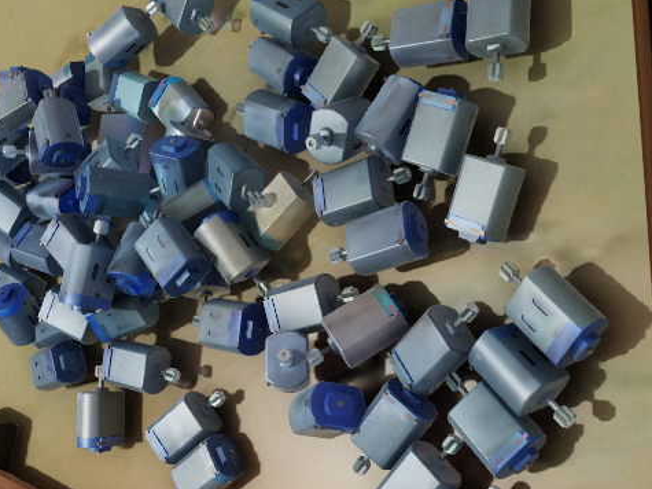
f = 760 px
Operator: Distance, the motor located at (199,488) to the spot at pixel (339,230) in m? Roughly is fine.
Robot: 0.11 m
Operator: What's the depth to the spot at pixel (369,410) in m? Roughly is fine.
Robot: 0.25 m
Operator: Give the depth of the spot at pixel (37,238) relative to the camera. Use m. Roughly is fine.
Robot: 0.34 m
